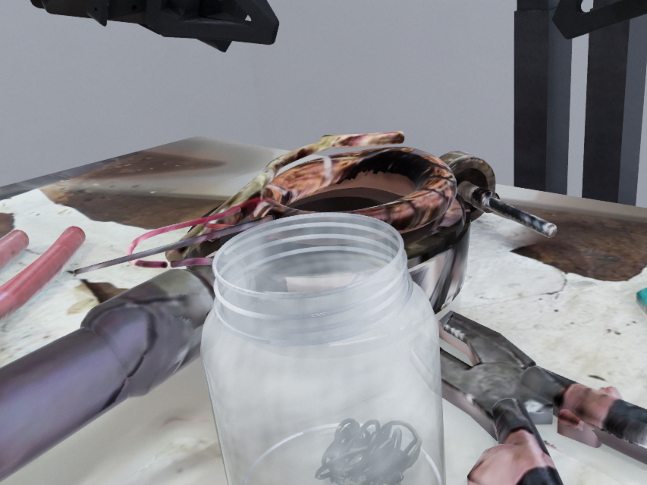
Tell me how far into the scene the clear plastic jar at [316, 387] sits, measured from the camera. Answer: Roughly 19.5 cm.
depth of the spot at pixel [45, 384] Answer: Maybe 24.8 cm.
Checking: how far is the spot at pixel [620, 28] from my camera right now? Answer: Estimated at 80.6 cm.
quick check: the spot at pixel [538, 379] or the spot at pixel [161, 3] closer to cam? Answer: The spot at pixel [538, 379].
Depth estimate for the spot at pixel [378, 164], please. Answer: It's about 37.5 cm away.
